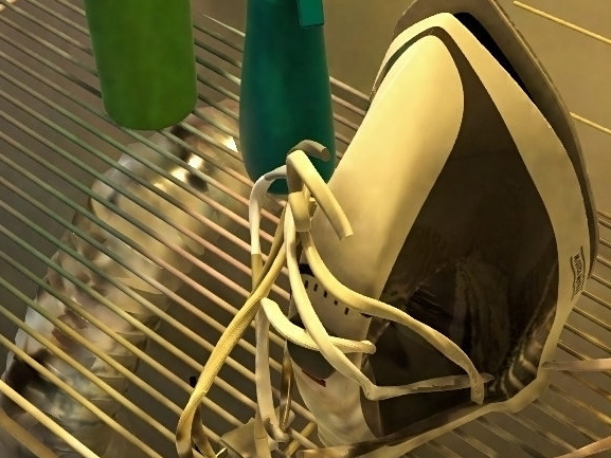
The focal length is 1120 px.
Between the green cylinder at [132, 60] and the steam iron at [442, 297], the one more in the foreground is the steam iron.
Between the point at [506, 62] and the point at [411, 399], the one more in the foreground is the point at [506, 62].
Between the point at [385, 160] and the point at [559, 237], the one more in the foreground is the point at [385, 160].
Between the point at [525, 90] and the point at [198, 251], the one more in the foreground is the point at [525, 90].
